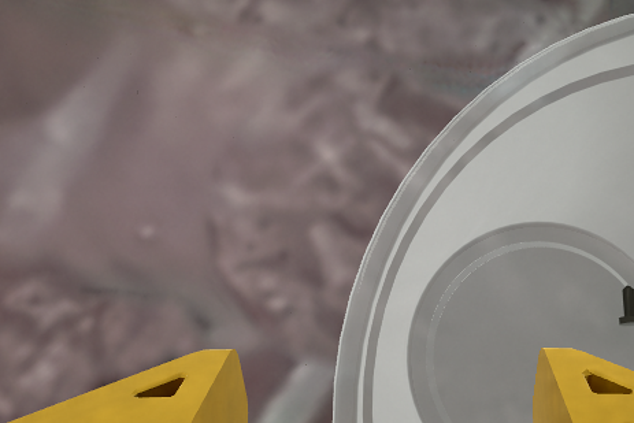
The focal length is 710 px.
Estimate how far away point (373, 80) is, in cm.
22.9
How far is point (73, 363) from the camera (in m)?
0.212
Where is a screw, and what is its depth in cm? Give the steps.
Position in the image: (630, 293)
Opposite edges: (631, 287), (631, 326)
Size in the image = 326 - 287 = 39 px
Real size ≈ 1.2 cm
Depth = focal length · real size / size in the image = 710 · 1.2 / 39 = 21.8 cm
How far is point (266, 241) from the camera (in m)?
0.220
